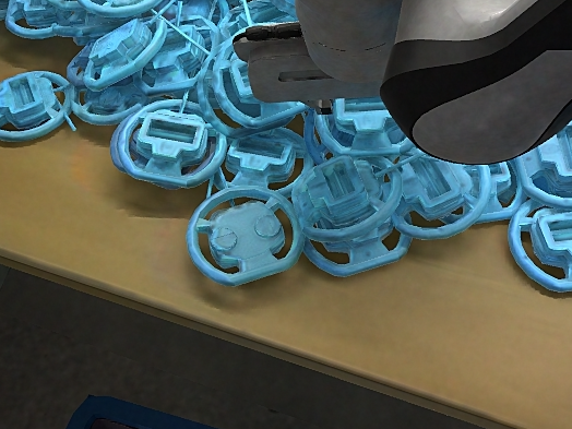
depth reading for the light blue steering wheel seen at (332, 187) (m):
0.64
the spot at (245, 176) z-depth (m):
0.68
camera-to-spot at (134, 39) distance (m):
0.70
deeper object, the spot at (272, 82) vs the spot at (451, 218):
spot at (451, 218)
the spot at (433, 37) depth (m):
0.35
